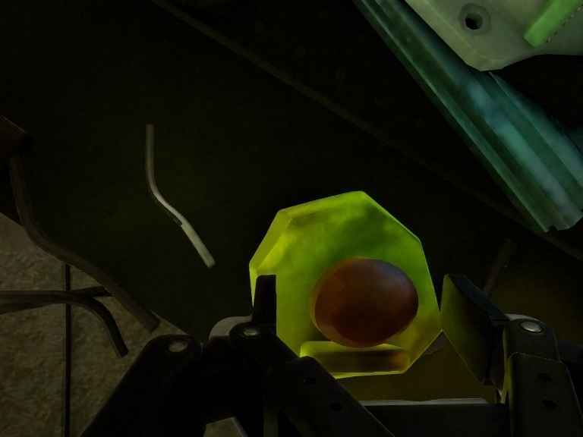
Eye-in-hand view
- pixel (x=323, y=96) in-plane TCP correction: Left by 0.1 in, then up by 2.7 in.
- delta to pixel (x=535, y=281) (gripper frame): Right by 4.7 in, then down by 1.3 in, then forward by 3.0 in.
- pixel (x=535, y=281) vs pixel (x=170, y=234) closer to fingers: Pixel (x=170, y=234).
